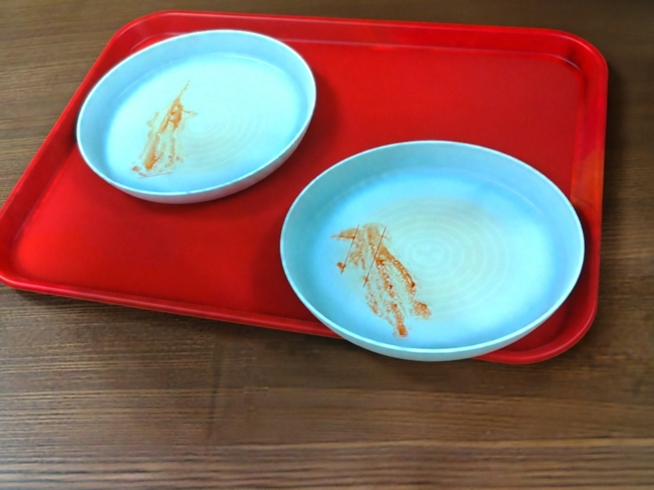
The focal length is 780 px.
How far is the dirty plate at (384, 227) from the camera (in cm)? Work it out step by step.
True size ≈ 18.5 cm
Edges: (280, 251), (584, 251)
Apparent size = 584 - 280 = 304 px
Depth = focal length * true size / apparent size = 780 * 18.5 / 304 = 47.5 cm
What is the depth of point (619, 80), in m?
0.593
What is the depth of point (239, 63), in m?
0.649
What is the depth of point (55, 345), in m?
0.502
